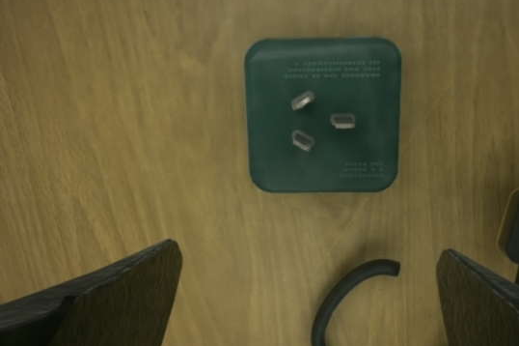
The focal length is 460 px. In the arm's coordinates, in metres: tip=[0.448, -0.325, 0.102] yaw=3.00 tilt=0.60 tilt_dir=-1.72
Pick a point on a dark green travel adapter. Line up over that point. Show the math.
Dark green travel adapter: at (338, 124)
Going straight down, the gripper lands at: (311, 168)
Gap right in the image ≈ 0.009 m
Gap up in the image ≈ 0.032 m
Image right, in the arm's axes = (cos(yaw), sin(yaw)) = (cos(3.00), sin(3.00)) = (-0.990, 0.141)
Image up, in the arm's axes = (-sin(yaw), cos(yaw)) = (-0.141, -0.990)
Move = gap right × image right + gap up × image up = 0.009 × (-0.990, 0.141) + 0.032 × (-0.141, -0.990) = (-0.013, -0.030) m
Goal = tip + move = (0.448, -0.325) + (-0.013, -0.030) = (0.435, -0.355) m
Distance to move = √((-0.013)² + (-0.030)²) = 0.033 m
Lined up before moving (within 0.02 m)? 0.033 ≥ 0.02, so no
